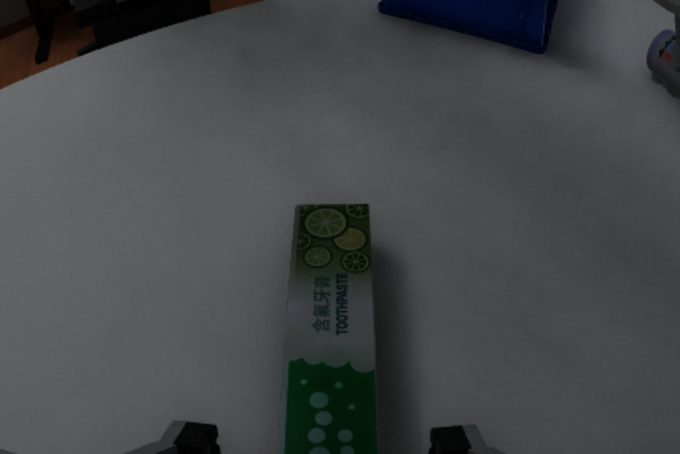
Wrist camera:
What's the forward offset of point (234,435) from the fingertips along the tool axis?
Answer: Around 2.8cm forward.
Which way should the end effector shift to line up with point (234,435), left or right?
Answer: left
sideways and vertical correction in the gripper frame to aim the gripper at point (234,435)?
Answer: You'd move 3.7cm left and 1.6cm down.
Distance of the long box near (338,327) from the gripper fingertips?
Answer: 4.7cm.
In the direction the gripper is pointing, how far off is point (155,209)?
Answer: About 11.6cm, forward only.
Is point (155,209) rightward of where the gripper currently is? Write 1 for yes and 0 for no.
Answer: 0
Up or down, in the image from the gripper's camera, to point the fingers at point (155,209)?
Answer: Nudge it up.
